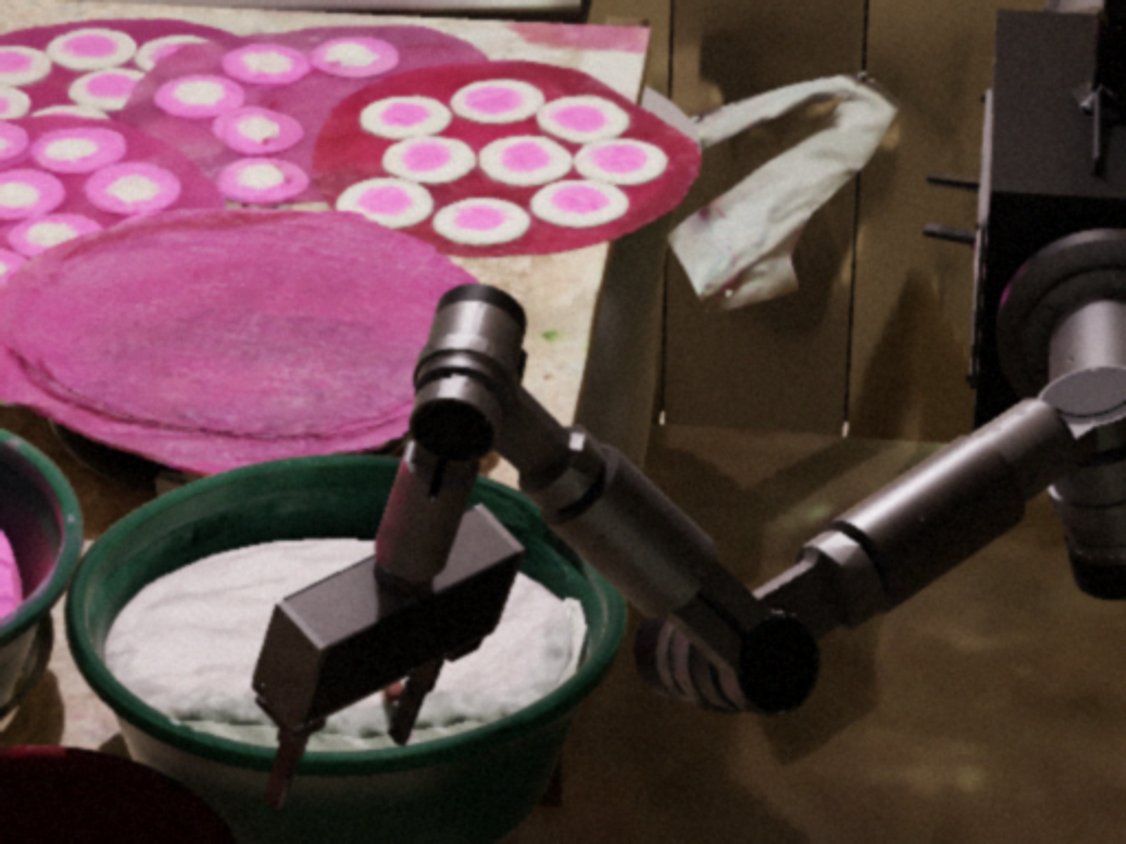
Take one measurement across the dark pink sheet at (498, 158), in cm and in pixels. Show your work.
Physical span ~ 34.6 cm
Edges: (312, 158), (701, 158)
Apparent span = 701 - 312 = 389 px
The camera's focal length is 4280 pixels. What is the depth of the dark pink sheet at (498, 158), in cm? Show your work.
Distance from the camera = focal length * physical span / apparent span = 4280 * 34.6 / 389 = 380.7 cm
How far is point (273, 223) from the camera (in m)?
3.545
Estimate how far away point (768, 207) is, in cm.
427.4
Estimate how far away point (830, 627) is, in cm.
262.5
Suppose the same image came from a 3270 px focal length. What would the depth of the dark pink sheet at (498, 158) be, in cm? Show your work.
Distance from the camera = focal length * physical span / apparent span = 3270 * 34.6 / 389 = 290.9 cm
